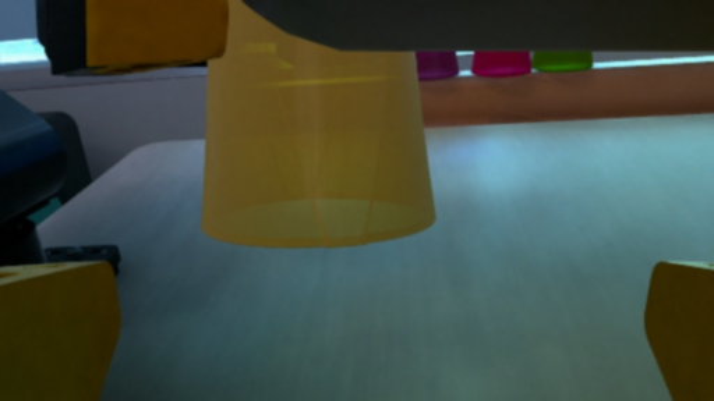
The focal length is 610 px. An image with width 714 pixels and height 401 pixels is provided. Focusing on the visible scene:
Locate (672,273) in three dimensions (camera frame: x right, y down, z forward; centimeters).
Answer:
(5.3, 1.2, 10.2)

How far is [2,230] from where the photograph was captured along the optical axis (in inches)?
14.80

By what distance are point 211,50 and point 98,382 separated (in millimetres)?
87

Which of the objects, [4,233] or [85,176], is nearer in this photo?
[4,233]

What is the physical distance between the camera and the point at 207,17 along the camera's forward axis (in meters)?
0.15

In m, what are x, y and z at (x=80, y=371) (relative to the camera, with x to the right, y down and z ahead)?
(-0.043, 0.027, 0.095)

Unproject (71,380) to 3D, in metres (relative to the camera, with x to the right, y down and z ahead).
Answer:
(-0.043, 0.027, 0.092)

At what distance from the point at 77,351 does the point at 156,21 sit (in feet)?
0.30

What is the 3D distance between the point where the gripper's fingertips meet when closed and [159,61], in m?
0.09

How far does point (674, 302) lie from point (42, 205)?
404 millimetres

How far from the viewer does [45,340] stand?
0.276 feet

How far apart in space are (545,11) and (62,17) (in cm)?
18.2

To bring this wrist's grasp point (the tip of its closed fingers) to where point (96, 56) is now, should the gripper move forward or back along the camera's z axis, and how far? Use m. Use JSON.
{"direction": "forward", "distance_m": 0.049}

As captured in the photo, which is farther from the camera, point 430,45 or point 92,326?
point 92,326

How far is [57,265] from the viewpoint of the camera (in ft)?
0.33

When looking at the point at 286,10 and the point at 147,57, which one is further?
the point at 147,57

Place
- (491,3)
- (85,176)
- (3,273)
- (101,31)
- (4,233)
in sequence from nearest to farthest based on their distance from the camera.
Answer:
(491,3) < (3,273) < (101,31) < (4,233) < (85,176)

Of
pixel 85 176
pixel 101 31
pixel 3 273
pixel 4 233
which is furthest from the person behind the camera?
pixel 85 176

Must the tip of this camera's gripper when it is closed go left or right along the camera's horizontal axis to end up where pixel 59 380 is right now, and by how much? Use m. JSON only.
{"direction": "left", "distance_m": 0.048}

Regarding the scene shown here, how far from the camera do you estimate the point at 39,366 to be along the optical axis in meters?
0.08

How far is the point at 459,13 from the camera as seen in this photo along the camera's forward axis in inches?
0.81

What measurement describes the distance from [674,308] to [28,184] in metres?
0.35

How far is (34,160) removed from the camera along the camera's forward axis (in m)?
0.36

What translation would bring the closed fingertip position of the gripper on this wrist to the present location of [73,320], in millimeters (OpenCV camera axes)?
(-48, 3, -18)

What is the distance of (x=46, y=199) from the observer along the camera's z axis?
1.348 feet

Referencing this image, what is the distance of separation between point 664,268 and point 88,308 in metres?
0.10

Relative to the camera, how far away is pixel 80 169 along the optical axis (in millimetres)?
1497
